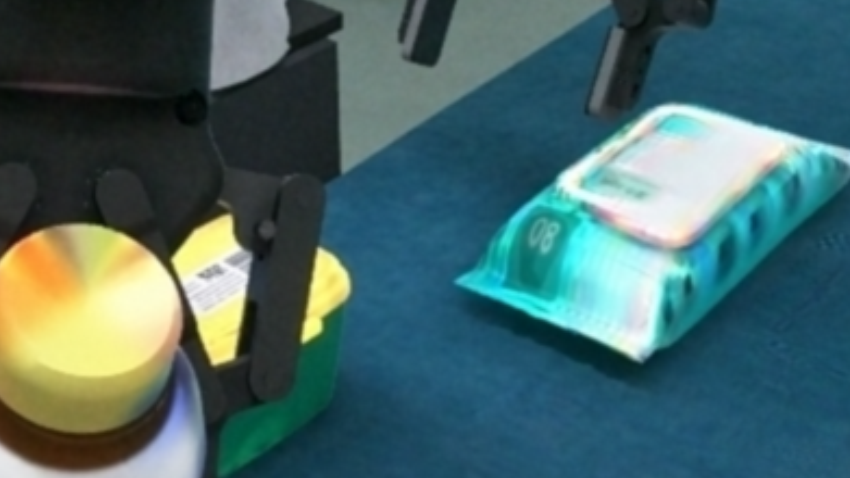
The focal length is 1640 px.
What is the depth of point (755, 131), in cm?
76.5
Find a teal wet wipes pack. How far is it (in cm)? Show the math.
Location: (646, 242)
Endpoints: (595, 148), (728, 290)
Apparent size = sqrt((728 - 595)**2 + (290 - 148)**2) = 195 px
Actual size ~ 8.9 cm
Depth = focal length * actual size / apparent size = 1640 * 8.9 / 195 = 74.9 cm
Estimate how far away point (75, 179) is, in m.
0.412
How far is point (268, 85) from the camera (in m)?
0.946
